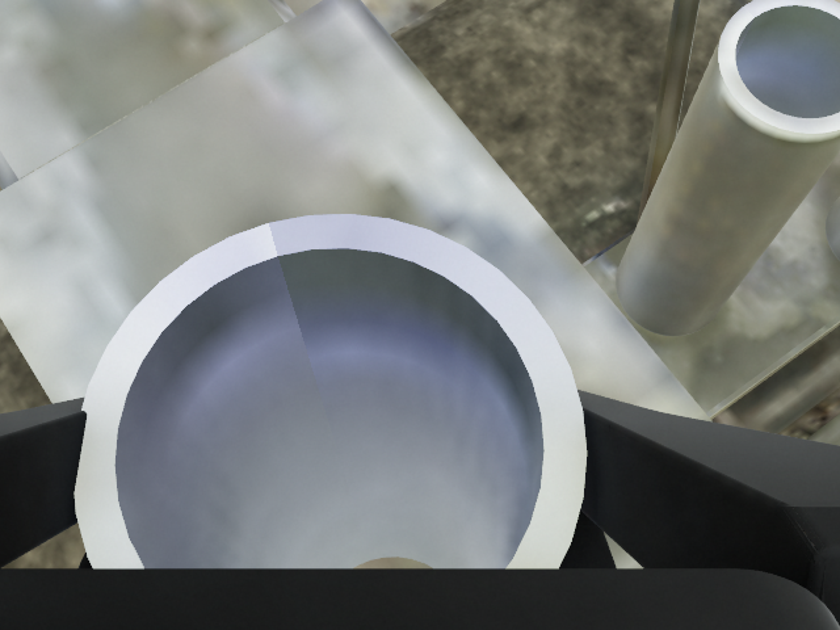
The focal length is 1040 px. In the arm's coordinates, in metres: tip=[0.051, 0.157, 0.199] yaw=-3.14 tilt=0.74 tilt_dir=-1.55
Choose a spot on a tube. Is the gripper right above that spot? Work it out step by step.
Tube: at (713, 179)
Spot straight below the gripper: (401, 599)
Offset right in the image: about 0.096 m
Offset up in the image: about 0.116 m
Image right, in the arm's axes = (cos(yaw), sin(yaw)) = (cos(-3.14), sin(-3.14)) = (-1.000, -0.002)
Image up, in the arm's axes = (-sin(yaw), cos(yaw)) = (0.002, -1.000)
Move = offset right * image right + offset up * image up = 0.096 * (-1.000, -0.002) + 0.116 * (0.002, -1.000) = (-0.096, -0.116) m
New position = tip + move = (0.051, 0.157) + (-0.096, -0.116) = (-0.045, 0.041) m
Distance to move = sqrt((-0.096)^2 + (-0.116)^2) = 0.151 m
Lined up (within 0.02 m)? 0.151 >= 0.02, so no
